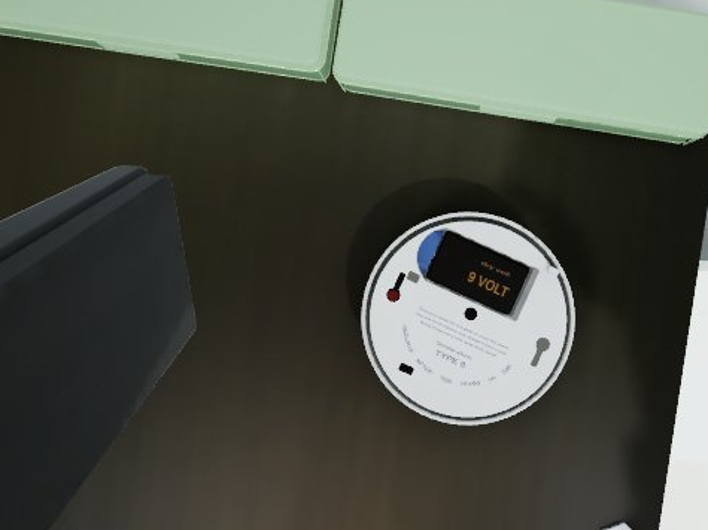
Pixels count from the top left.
(1) How far is the black battery near (476, 282) from the end of the gripper fingers?
Solution: Approximately 19.9 cm
(2) How far sideways, vertically and forward or back is the white smoke detector near (412, 350) from the tool tip?
Solution: Left 1.7 cm / down 12.2 cm / forward 16.1 cm
(3) What is the depth gap between the gripper fingertips and the green plastic box near (462, 45), along the approach direction only?
Solution: Approximately 22.6 cm
(4) How far must the fingertips go to be at the point at (438, 241)?
Solution: Approximately 20.1 cm
(5) Along the line the hand is pointing, how far ahead of the fingertips does the point at (428, 335) lie?
Solution: Approximately 16.4 cm
(6) hmm, the point at (514, 294)... left of my hand or right?
Solution: Right
(7) Sideways move to line up with the green plastic box near (462, 45), please.
Solution: Right 0.7 cm
(8) Gripper-to-point at (428, 335) alignment offset, please.
Solution: Left 0.9 cm / down 11.6 cm
